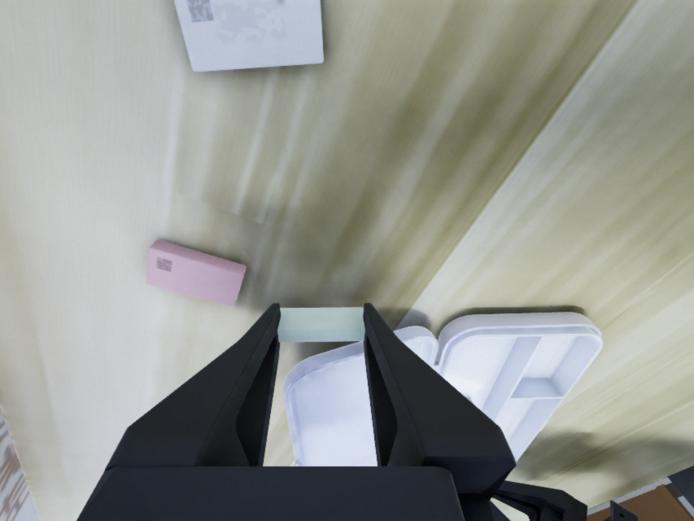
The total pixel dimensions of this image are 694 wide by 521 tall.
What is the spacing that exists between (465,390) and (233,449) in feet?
0.616

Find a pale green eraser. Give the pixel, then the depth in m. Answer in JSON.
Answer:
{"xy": [351, 327], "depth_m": 0.132}

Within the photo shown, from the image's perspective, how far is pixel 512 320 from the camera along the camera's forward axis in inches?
6.73

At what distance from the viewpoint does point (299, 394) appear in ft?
0.525

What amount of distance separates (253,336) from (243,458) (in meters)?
0.036

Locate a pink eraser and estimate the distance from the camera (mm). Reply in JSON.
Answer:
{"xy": [187, 269], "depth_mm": 137}

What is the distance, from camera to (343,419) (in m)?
0.196

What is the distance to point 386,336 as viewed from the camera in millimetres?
104

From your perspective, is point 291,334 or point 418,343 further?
point 418,343

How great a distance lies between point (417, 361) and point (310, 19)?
0.360ft

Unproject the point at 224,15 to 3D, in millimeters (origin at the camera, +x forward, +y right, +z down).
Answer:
(87, -38, -74)

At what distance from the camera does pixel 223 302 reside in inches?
5.90

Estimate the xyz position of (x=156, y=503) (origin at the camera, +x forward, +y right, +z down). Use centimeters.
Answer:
(5.2, -3.6, 4.5)

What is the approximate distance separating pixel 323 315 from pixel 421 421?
7.8cm

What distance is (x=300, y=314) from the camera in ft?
0.452

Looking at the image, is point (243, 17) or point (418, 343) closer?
point (243, 17)

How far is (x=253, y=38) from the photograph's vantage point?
0.297ft

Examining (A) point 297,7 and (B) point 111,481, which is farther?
(A) point 297,7

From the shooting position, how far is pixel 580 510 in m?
0.245
